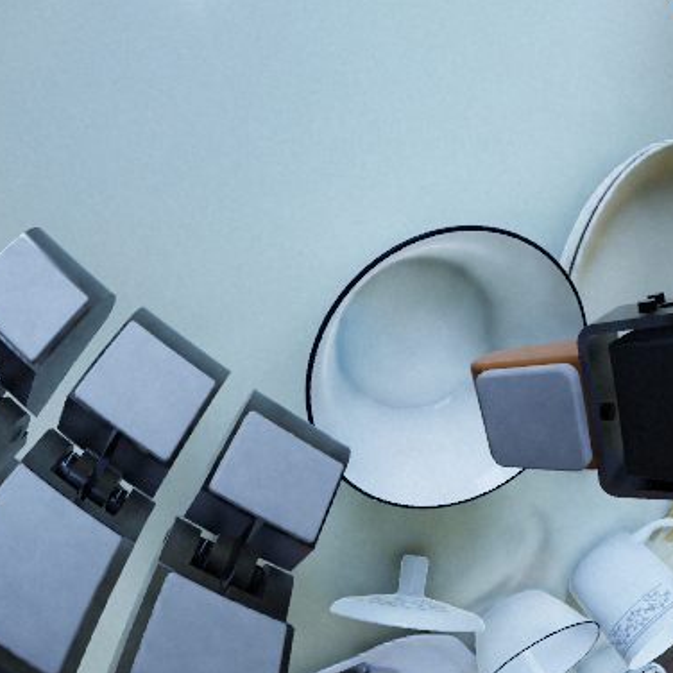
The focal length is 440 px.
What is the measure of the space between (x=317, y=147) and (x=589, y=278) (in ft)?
0.481

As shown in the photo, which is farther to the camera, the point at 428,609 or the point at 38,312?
the point at 428,609

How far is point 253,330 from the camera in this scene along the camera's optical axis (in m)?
0.189

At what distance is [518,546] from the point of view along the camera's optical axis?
0.270 metres

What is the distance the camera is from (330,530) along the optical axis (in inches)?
9.12

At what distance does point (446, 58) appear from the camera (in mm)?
163

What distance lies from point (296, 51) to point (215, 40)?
0.110ft

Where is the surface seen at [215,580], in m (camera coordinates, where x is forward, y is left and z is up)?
(0.082, 0.028, -0.051)

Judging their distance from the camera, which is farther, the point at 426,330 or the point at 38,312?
the point at 426,330

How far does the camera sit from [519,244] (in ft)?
0.449

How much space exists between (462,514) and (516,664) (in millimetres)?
204

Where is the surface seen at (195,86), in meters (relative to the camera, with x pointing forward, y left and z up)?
(0.152, 0.059, 0.099)

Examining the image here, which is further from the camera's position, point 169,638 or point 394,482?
point 394,482

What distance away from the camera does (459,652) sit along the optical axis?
279 mm

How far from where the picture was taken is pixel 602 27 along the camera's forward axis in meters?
0.163

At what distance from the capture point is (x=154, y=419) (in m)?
0.091

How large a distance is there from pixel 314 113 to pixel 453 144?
2.44 inches
